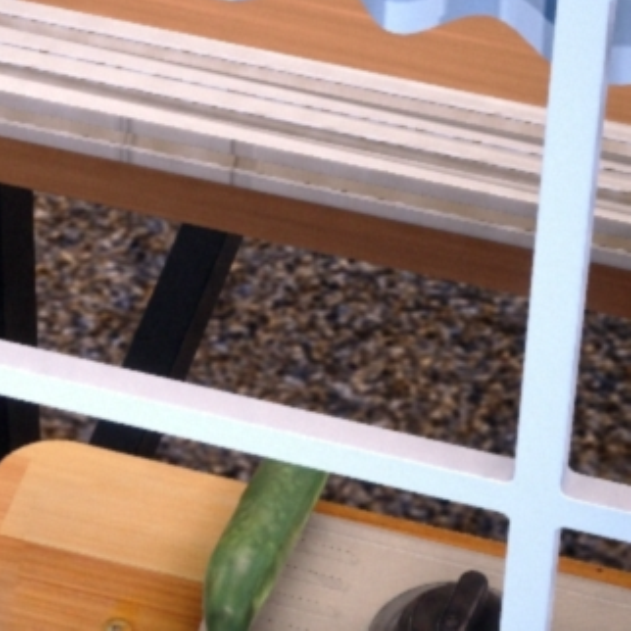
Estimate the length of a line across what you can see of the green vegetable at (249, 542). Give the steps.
True size ~ 1.9 cm
Edge pixels: (223, 529), (287, 561)
Size in pixels = sqrt((287 - 223)**2 + (561 - 529)**2) = 72 px
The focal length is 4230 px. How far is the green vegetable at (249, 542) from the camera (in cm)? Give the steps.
Depth = focal length * true size / size in pixels = 4230 * 1.9 / 72 = 111.6 cm
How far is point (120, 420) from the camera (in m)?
0.72
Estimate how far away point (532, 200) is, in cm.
121.4
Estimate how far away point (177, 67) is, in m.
1.26
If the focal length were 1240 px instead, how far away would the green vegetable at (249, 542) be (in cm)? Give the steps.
Depth = focal length * true size / size in pixels = 1240 * 1.9 / 72 = 32.7 cm
